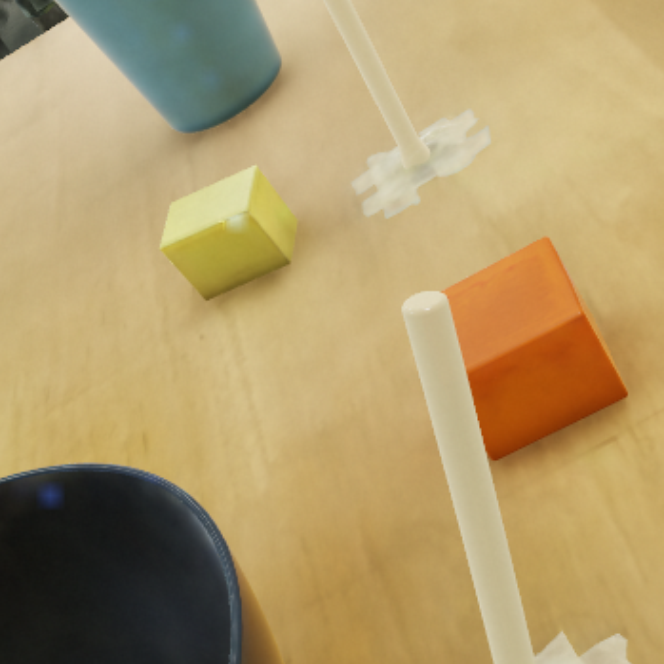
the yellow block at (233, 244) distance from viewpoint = 18 in
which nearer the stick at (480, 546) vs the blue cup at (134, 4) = the stick
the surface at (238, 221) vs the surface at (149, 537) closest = the surface at (149, 537)
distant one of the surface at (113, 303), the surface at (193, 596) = the surface at (113, 303)
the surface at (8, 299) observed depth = 22 in
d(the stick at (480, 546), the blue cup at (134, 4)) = 15 in
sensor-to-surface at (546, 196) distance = 16 in
